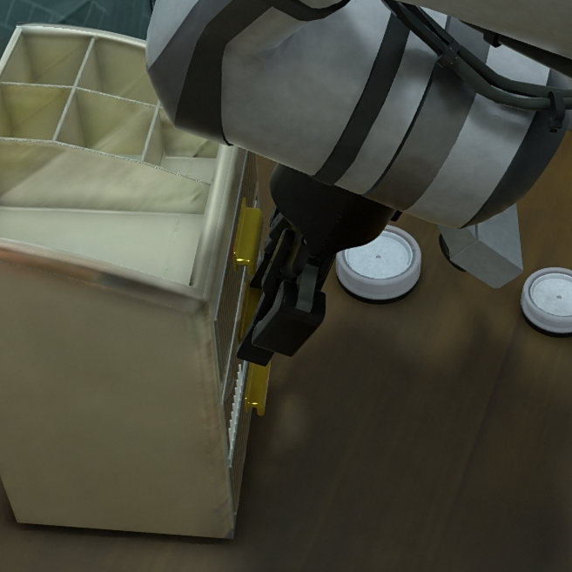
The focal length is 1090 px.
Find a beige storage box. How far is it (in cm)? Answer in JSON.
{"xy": [119, 285], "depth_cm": 57.4}
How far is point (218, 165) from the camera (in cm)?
65.1
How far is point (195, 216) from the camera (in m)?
0.66
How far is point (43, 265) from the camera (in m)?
0.57
